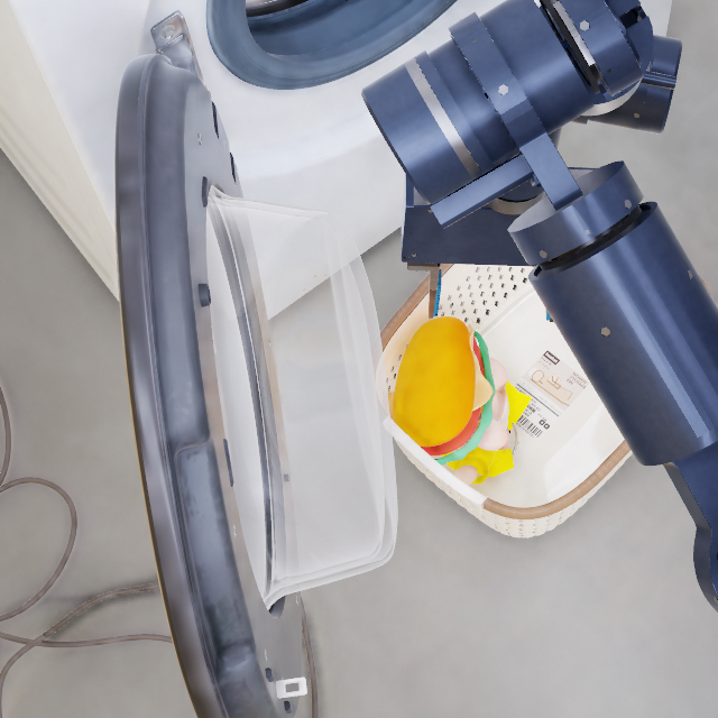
**Which is nearer to the camera, would you say: point (x=218, y=120) or point (x=580, y=419)?
A. point (x=580, y=419) B. point (x=218, y=120)**
B.

**Which is nearer to the camera, would you say: point (x=412, y=705) or point (x=208, y=525)?
A. point (x=208, y=525) B. point (x=412, y=705)**
A.

**Which is nearer to the camera, would you say: point (x=12, y=500) or point (x=254, y=641)?
A. point (x=254, y=641) B. point (x=12, y=500)**
A.

**please estimate depth for point (x=389, y=312)
A. 5.9 ft B. 9.1 ft C. 14.2 ft D. 3.8 ft**
A.

